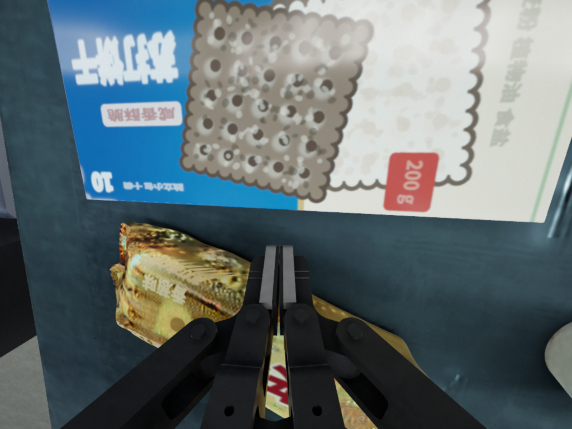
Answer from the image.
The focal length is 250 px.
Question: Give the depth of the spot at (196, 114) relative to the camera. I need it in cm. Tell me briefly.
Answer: Somewhere near 11.3cm.

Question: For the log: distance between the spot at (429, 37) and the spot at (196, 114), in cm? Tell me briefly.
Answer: Approximately 9.5cm.

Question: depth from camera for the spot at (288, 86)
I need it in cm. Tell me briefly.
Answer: Somewhere near 10.2cm.

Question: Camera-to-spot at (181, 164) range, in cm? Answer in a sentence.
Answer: That's 12.0cm.

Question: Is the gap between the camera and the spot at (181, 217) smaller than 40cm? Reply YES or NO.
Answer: YES

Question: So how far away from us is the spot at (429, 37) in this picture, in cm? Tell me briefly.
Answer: Estimated at 8.9cm.

